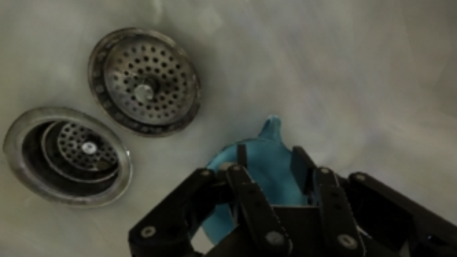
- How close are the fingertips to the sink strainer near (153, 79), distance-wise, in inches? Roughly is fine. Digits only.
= 4
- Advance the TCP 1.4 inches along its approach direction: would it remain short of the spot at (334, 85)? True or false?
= true
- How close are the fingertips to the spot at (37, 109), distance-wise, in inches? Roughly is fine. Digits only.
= 8
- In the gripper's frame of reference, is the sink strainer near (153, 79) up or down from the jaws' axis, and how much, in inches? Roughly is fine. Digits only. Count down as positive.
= -2
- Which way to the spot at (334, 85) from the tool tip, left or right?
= right
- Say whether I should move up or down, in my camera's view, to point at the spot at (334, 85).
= up
